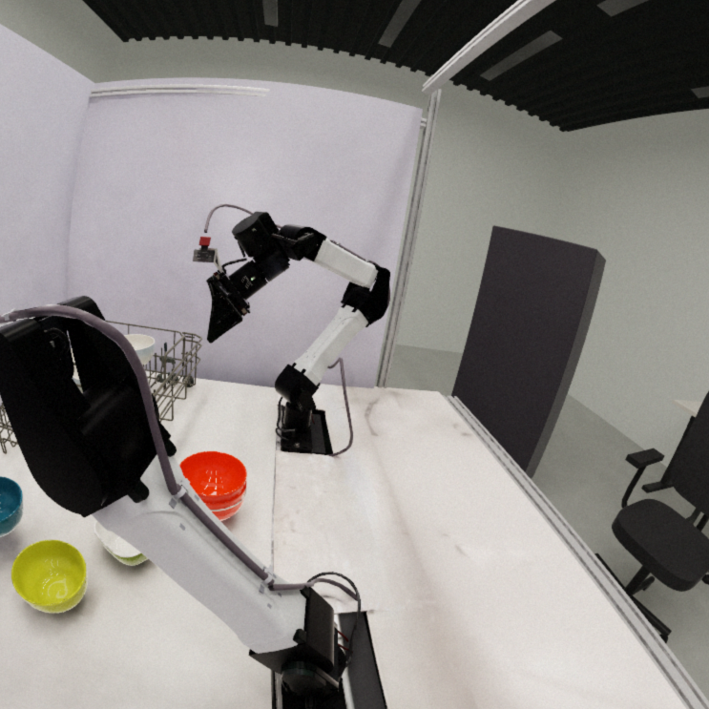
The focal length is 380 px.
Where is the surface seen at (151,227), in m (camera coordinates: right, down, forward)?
(-0.599, -0.375, 0.953)

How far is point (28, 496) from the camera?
451 mm

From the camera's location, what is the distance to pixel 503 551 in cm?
57.9

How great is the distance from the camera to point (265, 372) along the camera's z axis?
114.9 centimetres

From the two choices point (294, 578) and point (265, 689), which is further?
point (294, 578)

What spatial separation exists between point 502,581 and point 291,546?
0.35 meters

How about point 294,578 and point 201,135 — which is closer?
point 294,578

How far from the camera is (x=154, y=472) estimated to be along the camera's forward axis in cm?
21.7

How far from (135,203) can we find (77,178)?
0.803 ft

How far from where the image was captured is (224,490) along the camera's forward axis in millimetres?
578

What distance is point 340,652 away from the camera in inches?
12.50

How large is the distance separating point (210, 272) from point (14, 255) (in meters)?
0.58

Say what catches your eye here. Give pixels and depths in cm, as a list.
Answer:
- grey dish rack (190,380): 97.4 cm
- green bowl (42,579): 32.2 cm

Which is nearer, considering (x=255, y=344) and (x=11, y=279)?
(x=11, y=279)

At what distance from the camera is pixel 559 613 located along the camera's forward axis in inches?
17.16

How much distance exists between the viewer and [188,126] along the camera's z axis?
87.6 cm

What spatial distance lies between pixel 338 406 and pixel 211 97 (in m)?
0.98

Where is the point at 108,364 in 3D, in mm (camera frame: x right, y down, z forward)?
(-166, 6, 216)
